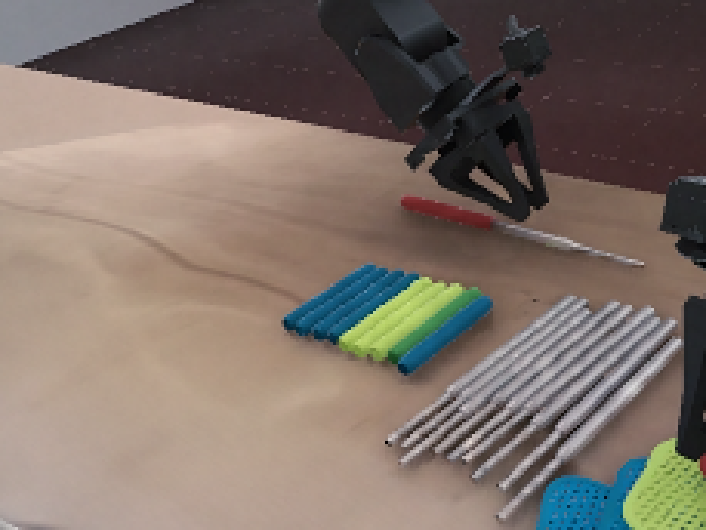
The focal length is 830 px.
Operator: I'd like the distance from the camera to the spot at pixel (442, 211). Tell me briefly.
Robot: The distance from the camera to the spot at pixel (442, 211) is 770 millimetres.
Operator: I'd like the distance from the camera to the spot at pixel (556, 374). Tell me briefly.
Robot: The distance from the camera to the spot at pixel (556, 374) is 554 millimetres.
Operator: I'd like the distance from the camera to the spot at pixel (701, 371). Tell me briefly.
Robot: The distance from the camera to the spot at pixel (701, 371) is 417 millimetres.
Operator: I'd like the distance from the camera to the yellow-green grip near (362, 346). Tell me briefly.
Robot: The distance from the camera to the yellow-green grip near (362, 346) is 598 millimetres.
Operator: I'd like the distance from the camera to the spot at pixel (371, 32). Tell me briefly.
Robot: The distance from the camera to the spot at pixel (371, 32) is 701 millimetres.
